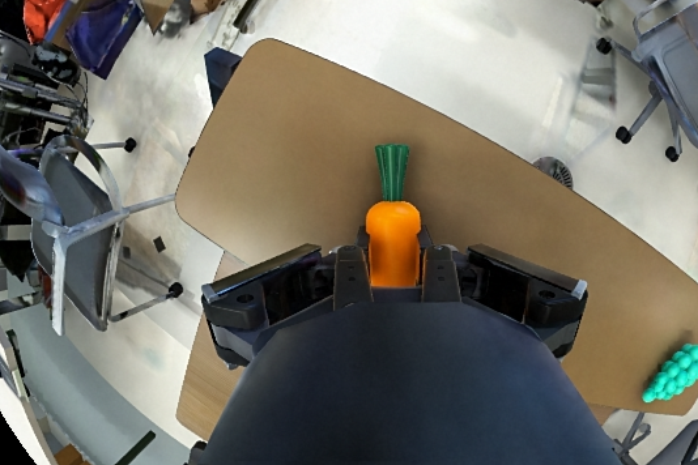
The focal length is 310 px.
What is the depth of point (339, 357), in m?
0.04
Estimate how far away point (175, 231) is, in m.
1.02
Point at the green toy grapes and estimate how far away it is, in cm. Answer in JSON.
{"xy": [692, 357], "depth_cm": 15.6}
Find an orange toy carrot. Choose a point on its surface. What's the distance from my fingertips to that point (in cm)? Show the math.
Where the fingertips would meet: at (392, 241), depth ≈ 18.3 cm
Orange toy carrot: at (387, 243), depth ≈ 15.6 cm
Forward = object depth - fingertip depth = 15.6 - 18.3 = -2.7 cm
Right of the fingertips ≈ -0.3 cm
Down from the fingertips ≈ -0.4 cm
Straight-line distance = √(forward² + right² + down²) = √((-2.7)² + (-0.3)² + (-0.4)²) = 2.7 cm
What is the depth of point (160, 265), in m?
1.02
